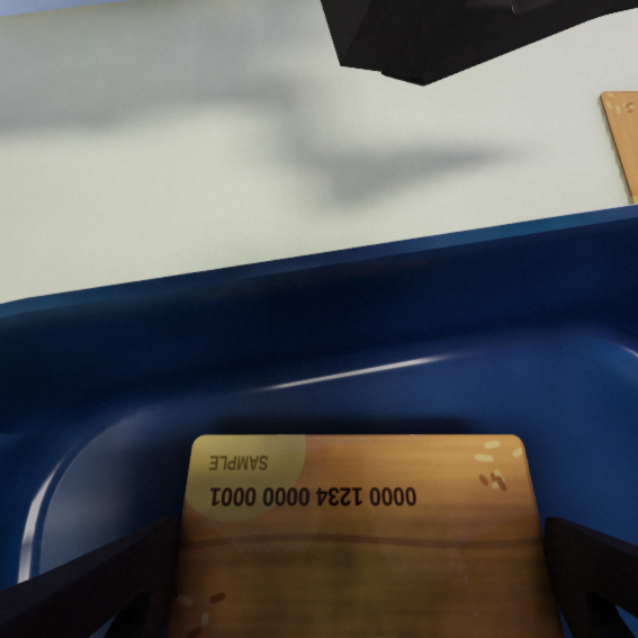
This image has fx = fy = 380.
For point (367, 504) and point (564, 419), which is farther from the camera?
Point (564, 419) is more distant.
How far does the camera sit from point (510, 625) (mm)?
82 millimetres from the camera.
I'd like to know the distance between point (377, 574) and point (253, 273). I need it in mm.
That's roughly 74 millimetres.
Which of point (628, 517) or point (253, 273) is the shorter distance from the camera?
Point (253, 273).
